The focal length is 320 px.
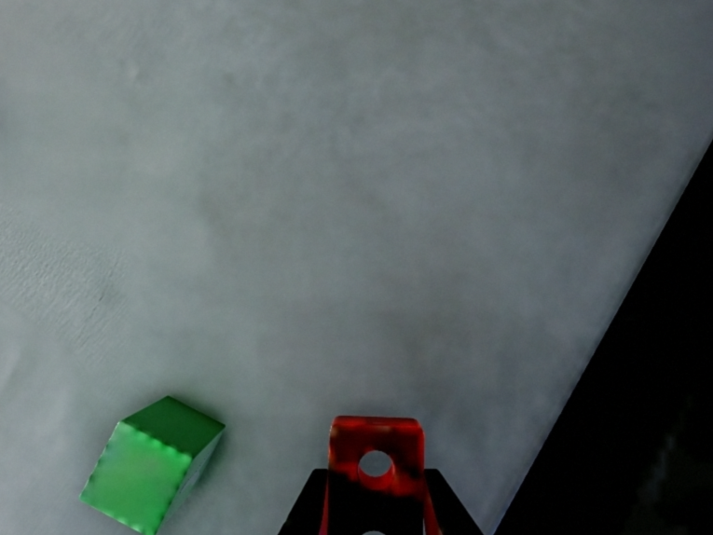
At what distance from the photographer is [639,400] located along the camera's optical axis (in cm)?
19.0

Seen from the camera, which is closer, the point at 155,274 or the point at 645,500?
the point at 155,274

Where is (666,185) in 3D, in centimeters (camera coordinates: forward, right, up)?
(13.7, 13.2, 3.5)

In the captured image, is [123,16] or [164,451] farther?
[123,16]

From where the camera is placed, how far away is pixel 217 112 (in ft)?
0.460

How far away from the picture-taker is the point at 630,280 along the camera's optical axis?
134 mm

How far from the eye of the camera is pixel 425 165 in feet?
0.453

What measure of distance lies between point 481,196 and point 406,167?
34 millimetres

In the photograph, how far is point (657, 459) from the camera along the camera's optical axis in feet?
0.533

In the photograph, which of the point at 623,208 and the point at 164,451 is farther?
the point at 623,208

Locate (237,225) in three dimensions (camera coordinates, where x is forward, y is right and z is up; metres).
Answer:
(0.136, -0.050, 0.018)

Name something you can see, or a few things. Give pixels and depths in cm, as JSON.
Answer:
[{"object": "green cube", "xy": [143, 446], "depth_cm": 10.3}, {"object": "red block", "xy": [382, 503], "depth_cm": 8.6}]

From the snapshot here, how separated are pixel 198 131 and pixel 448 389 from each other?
0.497ft

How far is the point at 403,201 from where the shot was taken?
0.137 m

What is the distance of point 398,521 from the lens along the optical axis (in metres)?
0.085

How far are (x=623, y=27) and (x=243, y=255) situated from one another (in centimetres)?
19.5

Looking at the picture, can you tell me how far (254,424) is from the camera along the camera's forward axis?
0.425 ft

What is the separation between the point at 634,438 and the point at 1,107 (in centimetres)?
35.2
